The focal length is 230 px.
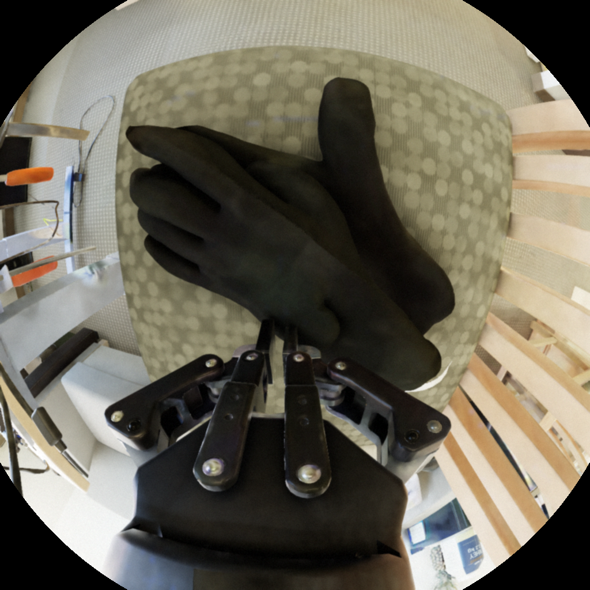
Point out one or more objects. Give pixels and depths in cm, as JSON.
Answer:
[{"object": "black glove", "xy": [229, 195], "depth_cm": 10.3}]

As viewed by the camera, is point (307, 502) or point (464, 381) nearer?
point (307, 502)

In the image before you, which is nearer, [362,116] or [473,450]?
[362,116]

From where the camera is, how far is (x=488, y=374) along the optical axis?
0.21m

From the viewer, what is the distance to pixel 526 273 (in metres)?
0.86

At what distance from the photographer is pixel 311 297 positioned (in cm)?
12.2

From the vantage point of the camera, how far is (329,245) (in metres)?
0.12

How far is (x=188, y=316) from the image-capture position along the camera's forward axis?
0.654 ft

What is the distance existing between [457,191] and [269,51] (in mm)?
196

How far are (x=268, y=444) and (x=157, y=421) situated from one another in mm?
43

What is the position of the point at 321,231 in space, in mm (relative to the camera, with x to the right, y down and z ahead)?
(13, -32, 117)

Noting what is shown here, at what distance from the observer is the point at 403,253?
0.15 meters

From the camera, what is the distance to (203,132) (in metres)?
0.11

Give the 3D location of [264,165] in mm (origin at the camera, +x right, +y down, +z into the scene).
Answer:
(-18, -75, 121)

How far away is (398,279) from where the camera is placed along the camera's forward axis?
15.8 cm

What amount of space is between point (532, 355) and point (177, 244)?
0.31m

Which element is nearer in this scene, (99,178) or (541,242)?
(541,242)

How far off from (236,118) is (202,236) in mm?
105
